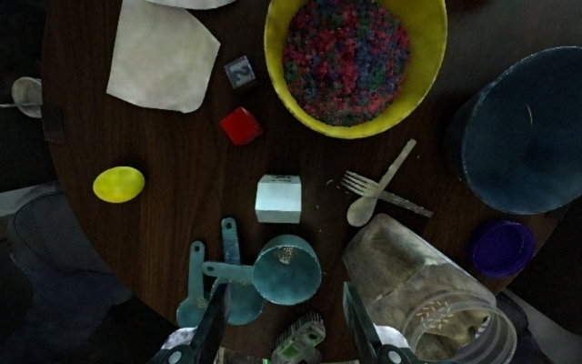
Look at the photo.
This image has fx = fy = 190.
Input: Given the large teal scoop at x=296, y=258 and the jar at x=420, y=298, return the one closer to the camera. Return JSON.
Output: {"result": "jar"}
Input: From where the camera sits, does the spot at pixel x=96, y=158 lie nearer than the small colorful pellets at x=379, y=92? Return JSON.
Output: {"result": false}
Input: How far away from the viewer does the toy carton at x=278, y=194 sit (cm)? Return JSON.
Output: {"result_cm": 21.7}
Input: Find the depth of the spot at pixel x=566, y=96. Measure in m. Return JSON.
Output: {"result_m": 0.224}
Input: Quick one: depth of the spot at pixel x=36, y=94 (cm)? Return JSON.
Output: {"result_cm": 71.3}
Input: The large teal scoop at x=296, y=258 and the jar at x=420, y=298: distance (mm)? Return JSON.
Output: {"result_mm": 174}
